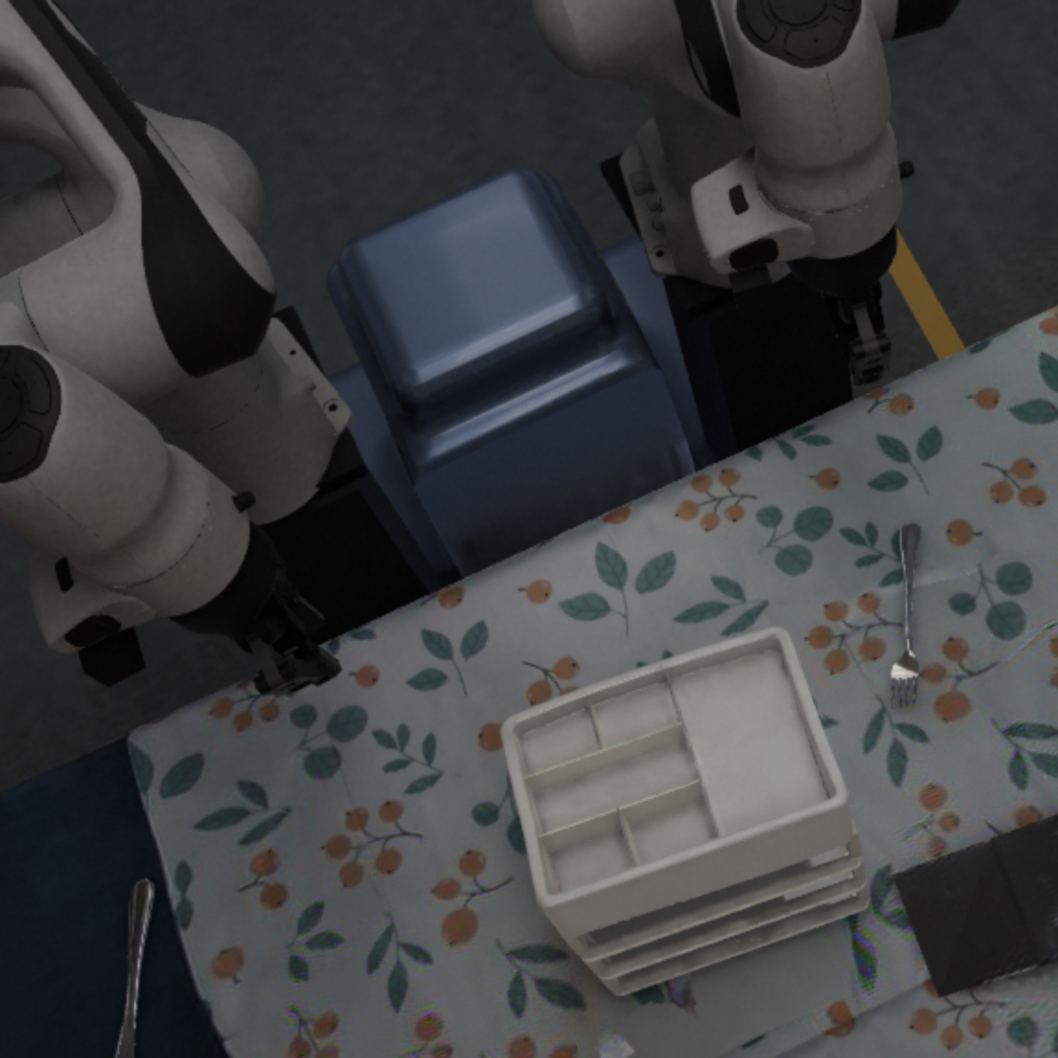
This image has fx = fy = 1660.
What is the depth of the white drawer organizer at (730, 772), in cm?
110.3
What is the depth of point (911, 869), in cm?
130.9
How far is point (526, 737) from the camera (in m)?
1.20
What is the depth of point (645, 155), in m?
1.56
